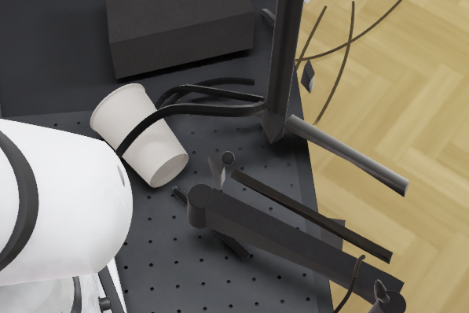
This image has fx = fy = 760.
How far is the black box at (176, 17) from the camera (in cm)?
98.7
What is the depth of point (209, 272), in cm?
90.4
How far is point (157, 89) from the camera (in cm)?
104.3
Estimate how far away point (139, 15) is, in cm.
99.5
